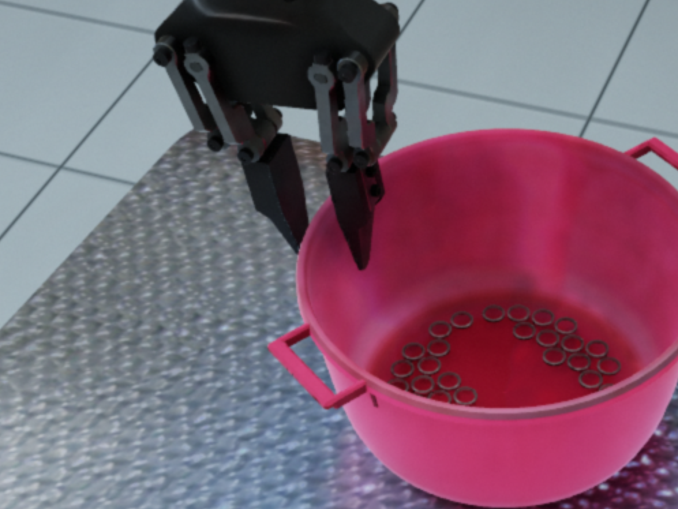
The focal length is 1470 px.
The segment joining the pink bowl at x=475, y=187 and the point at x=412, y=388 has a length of 9.5 centimetres.
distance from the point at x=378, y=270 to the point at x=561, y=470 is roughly 14.2 centimetres
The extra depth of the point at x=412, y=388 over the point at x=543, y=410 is 12.1 centimetres.
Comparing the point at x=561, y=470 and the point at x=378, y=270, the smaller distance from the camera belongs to the point at x=561, y=470.
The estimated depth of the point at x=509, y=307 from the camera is 68.1 centimetres.
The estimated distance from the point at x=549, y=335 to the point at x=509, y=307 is 2.5 centimetres.
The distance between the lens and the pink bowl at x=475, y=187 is 66.2 centimetres.
